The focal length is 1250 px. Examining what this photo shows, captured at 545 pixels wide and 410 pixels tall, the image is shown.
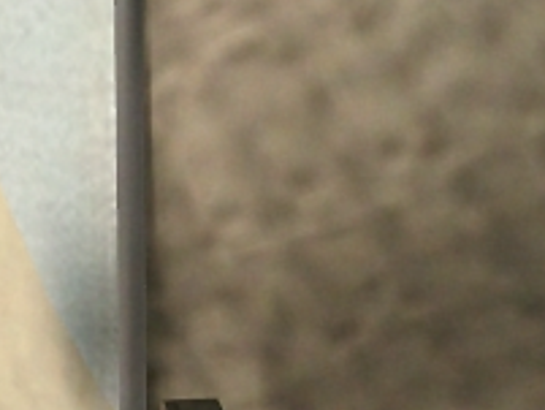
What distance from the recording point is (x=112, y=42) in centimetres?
15.9

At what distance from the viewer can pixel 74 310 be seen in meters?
0.170

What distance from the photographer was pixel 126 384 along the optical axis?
17.1cm

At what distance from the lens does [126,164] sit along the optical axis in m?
0.164

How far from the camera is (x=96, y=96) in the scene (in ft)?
0.530

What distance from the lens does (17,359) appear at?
17.6 cm

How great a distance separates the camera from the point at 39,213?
169mm

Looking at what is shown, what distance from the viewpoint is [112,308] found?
168mm
